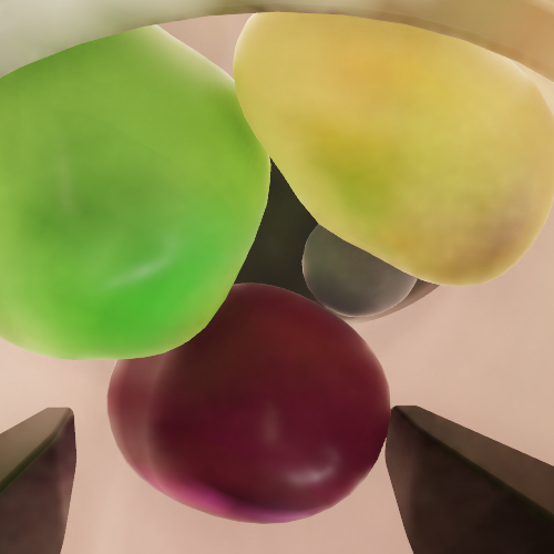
offset fingertips→the spot at pixel column 199, row 29, gripper frame, all three axes
[millimetres] Left: 5mm / up: 63mm / forward: 14mm.
wrist view, how much up or down to line the jaws with the spot at pixel column 268, row 281 in millimetres? Up: 22mm.
How far forward is the spot at pixel column 268, row 281, measured from the fingertips along where the gripper points in millimetres? Roughly 18mm.
